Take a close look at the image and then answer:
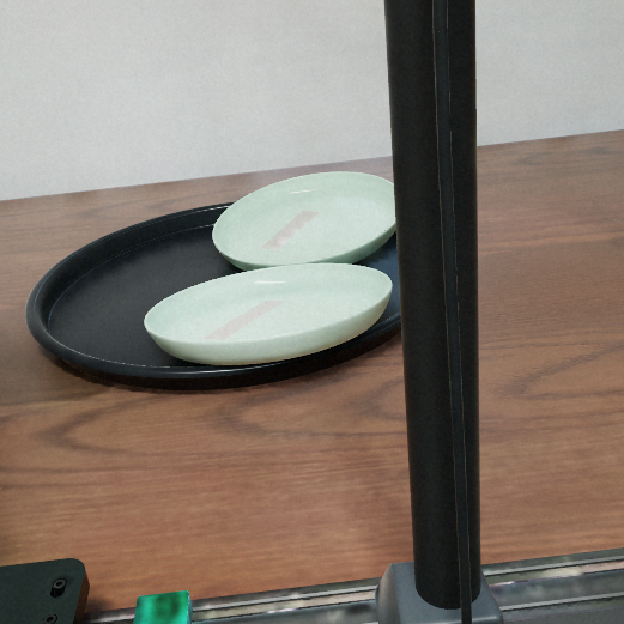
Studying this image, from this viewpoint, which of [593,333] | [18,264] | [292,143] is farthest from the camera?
[292,143]

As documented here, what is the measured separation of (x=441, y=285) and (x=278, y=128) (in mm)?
814

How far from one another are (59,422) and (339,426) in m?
0.192

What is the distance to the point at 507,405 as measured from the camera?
50.8cm

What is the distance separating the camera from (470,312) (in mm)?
250

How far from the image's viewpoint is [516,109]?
103.2 centimetres

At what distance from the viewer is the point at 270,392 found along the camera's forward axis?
1.796ft

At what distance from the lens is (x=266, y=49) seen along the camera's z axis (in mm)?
975

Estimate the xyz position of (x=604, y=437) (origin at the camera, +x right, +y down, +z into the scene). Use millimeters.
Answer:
(170, 73, 470)

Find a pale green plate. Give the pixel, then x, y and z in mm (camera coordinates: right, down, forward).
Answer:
(198, 317), at (-91, 5, 635)

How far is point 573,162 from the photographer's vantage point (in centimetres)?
94.7

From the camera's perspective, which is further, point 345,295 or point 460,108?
point 345,295

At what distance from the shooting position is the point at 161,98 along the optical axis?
991mm

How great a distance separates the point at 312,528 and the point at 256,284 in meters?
0.298

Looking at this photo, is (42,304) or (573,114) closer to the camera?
(42,304)

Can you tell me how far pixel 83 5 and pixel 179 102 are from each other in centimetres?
16.0

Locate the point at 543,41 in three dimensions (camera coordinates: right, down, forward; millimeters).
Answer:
(291, -341, 996)

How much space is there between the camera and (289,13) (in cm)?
95.8
